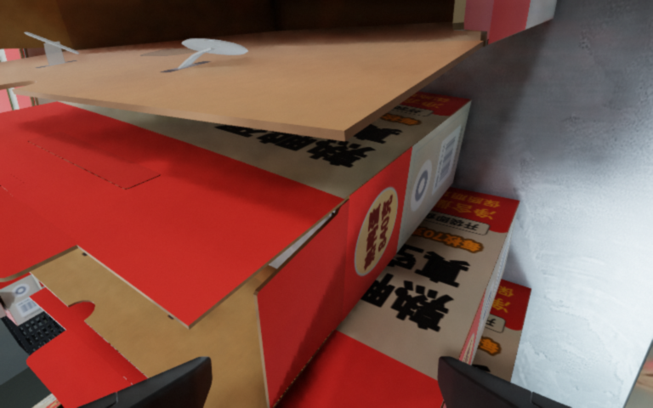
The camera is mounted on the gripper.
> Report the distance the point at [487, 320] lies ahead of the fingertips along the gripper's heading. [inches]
7.5 in.
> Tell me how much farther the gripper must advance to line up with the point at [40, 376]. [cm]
6.2 cm.
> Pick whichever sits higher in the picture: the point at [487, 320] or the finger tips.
The point at [487, 320].
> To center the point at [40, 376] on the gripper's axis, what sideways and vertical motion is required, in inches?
Left: 6.2 in, down: 2.0 in.
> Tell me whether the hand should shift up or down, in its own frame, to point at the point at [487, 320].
Down.
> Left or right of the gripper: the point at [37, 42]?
Left.
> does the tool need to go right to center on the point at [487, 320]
Yes.
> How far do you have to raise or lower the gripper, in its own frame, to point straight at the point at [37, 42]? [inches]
Up: 5.5 in.
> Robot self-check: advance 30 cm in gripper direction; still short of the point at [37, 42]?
No.
